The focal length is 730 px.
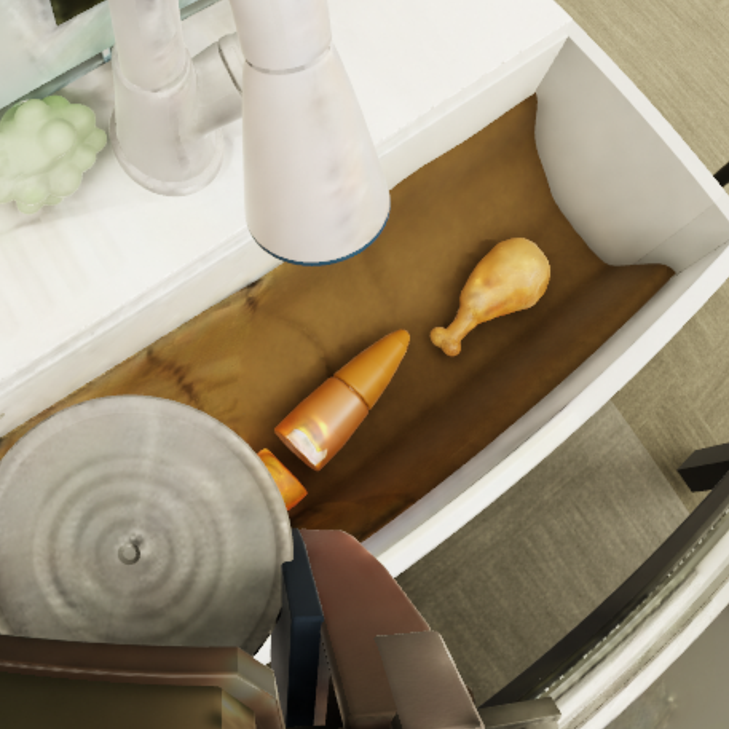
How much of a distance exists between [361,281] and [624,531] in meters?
0.63

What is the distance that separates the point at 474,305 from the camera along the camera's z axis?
0.44 metres

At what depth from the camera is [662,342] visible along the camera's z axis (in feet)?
1.11

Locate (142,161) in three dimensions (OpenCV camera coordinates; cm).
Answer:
(-9.2, -8.4, 28.5)

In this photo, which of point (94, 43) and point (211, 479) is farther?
point (94, 43)

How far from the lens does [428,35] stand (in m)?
0.34

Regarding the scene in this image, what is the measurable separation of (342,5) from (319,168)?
8.98 inches

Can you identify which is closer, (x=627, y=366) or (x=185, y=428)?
(x=185, y=428)

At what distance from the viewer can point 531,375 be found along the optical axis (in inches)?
15.98

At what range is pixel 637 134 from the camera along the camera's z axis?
37.9 cm

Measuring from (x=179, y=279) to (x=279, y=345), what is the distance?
11.8 centimetres

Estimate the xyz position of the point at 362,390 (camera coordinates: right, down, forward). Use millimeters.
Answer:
(-1, 14, 401)

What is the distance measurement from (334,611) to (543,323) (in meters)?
0.40

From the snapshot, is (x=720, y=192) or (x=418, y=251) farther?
(x=418, y=251)

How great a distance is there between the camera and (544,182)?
0.47m

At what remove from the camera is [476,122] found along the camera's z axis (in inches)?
15.54

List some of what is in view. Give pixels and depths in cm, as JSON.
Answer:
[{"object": "light green bumpy toy", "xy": [29, 134], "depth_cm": 25.5}, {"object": "brown chicken drumstick", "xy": [511, 271], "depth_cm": 43.3}, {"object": "orange carrot", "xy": [313, 445], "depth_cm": 38.8}]

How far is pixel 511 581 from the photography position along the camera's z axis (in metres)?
0.86
